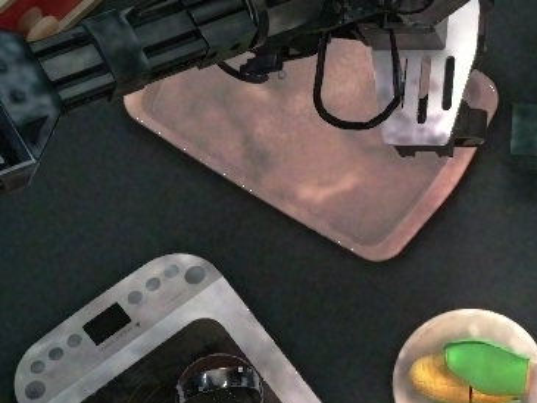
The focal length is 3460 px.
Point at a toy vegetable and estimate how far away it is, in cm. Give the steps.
Position in the image: (458, 386)
Opposite edges: (409, 378), (531, 378)
Size in the image = 531 - 409 = 122 px
Actual size: about 7.7 cm
Depth = focal length * actual size / size in the image = 3460 * 7.7 / 122 = 218.4 cm
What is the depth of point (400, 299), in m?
2.25
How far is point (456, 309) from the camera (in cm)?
224.2
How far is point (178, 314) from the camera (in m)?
2.21
